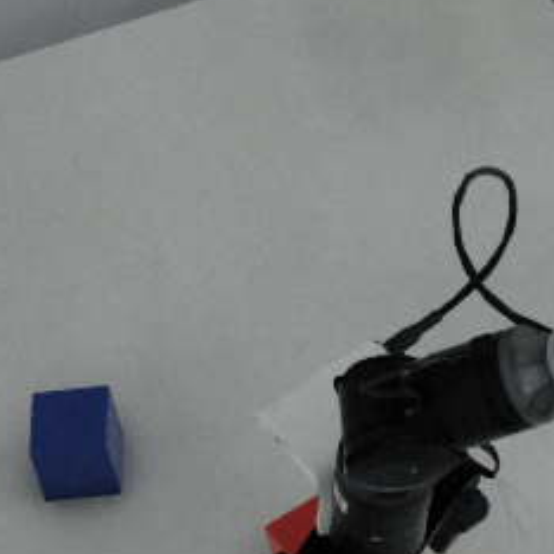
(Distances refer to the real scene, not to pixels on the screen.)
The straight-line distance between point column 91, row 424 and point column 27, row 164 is 0.3 metres.
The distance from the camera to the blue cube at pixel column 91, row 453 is 2.8 metres.
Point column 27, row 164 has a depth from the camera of 3.0 metres.
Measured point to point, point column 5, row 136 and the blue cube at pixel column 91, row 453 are 0.3 metres apart.
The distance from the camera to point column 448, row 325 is 2.9 metres.
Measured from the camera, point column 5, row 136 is 3.1 metres away.
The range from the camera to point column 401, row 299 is 2.9 metres.
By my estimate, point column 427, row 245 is 2.9 metres from the camera.
